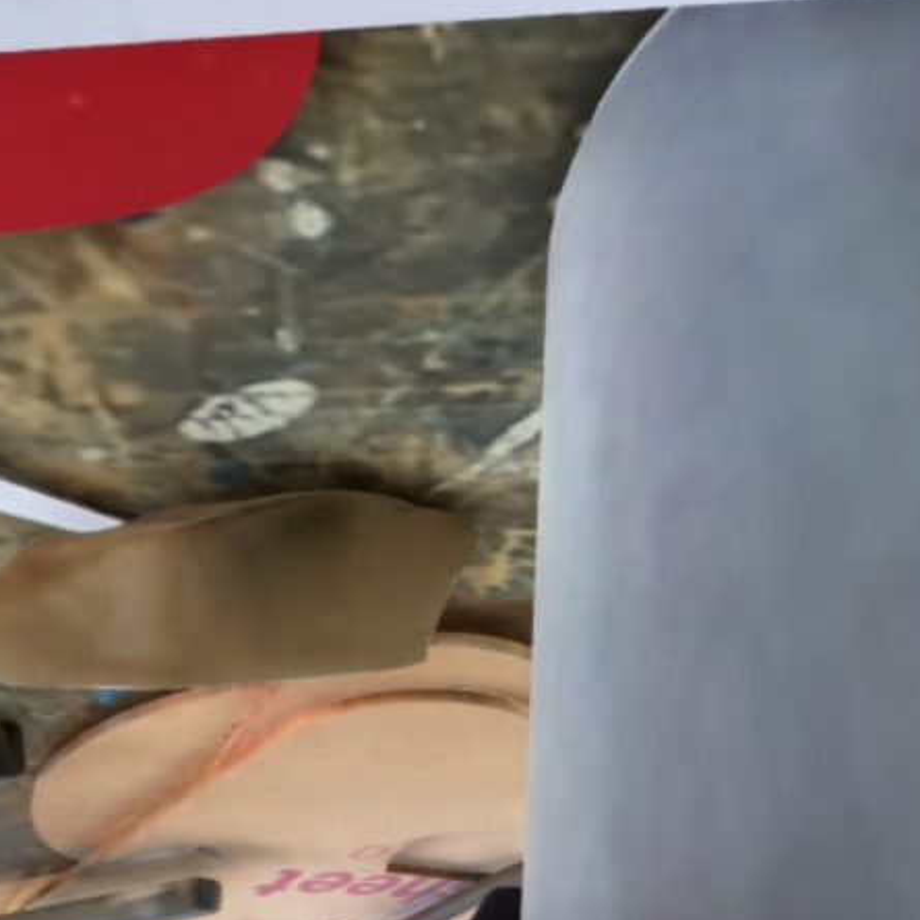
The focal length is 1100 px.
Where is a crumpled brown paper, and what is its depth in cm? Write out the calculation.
Location: (92, 588)
Opposite edges: (207, 504), (224, 686)
Size in pixels = √((224 − 207)² + (686 − 504)²) = 183 px
Physical size ≈ 2.8 cm
Distance from the camera = focal length × physical size / size in pixels = 1100 × 2.8 / 183 = 16.8 cm
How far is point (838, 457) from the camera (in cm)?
6.0
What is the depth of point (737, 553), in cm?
6.2
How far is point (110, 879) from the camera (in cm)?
29.3
